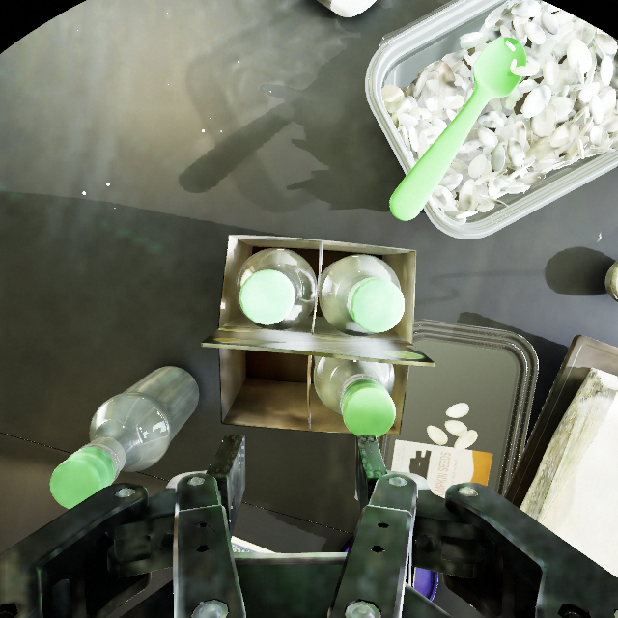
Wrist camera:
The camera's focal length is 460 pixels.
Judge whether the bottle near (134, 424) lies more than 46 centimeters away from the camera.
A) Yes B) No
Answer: B)
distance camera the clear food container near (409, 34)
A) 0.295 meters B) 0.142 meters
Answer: A)
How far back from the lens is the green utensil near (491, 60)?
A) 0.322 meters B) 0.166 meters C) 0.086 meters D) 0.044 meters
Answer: A)
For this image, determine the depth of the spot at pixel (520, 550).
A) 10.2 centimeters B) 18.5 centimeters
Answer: A)
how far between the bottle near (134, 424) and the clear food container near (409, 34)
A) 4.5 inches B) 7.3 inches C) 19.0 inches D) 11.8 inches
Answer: D)
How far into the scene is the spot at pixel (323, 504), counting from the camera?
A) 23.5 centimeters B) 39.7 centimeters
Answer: B)
